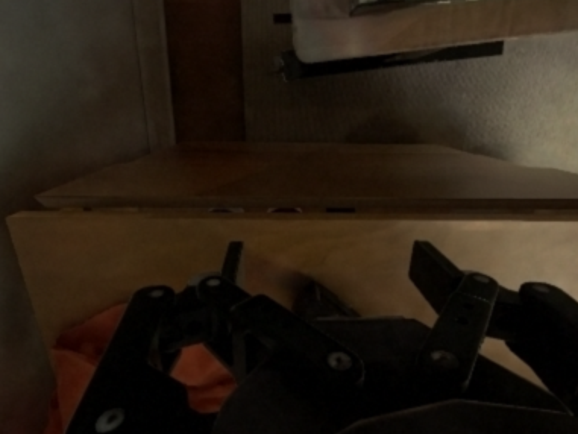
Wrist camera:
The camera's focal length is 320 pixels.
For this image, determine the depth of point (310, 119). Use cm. 106.2 centimeters
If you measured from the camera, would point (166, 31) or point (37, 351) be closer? point (37, 351)
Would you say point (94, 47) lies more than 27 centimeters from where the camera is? yes
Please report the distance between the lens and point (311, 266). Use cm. 37.0 centimeters
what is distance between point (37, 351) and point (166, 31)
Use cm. 89.6 centimeters
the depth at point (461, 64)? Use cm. 103.1 centimeters
